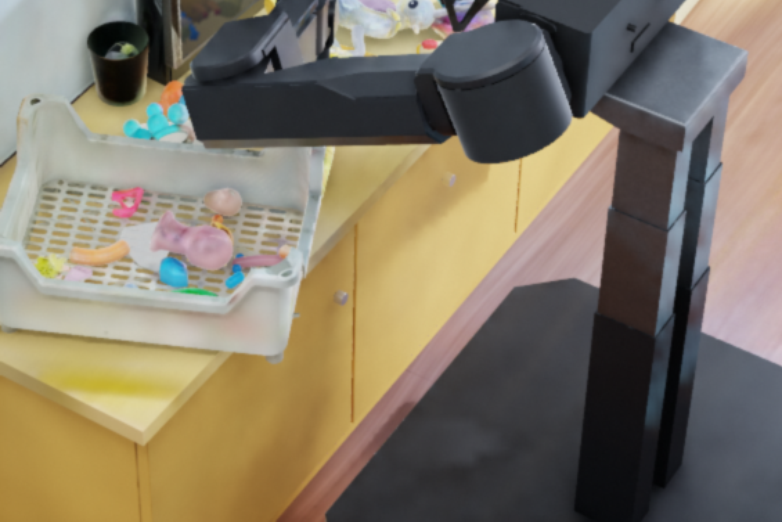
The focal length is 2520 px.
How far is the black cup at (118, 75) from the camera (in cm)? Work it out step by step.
Actual size ~ 11.3 cm
Endpoints: (118, 20), (118, 106)
Apparent size = 106 - 20 = 86 px
Distance from the camera = focal length * actual size / apparent size = 2520 * 11.3 / 86 = 331.1 cm
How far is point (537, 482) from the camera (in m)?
3.200
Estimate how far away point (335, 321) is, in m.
3.328
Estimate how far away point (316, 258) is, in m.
3.149
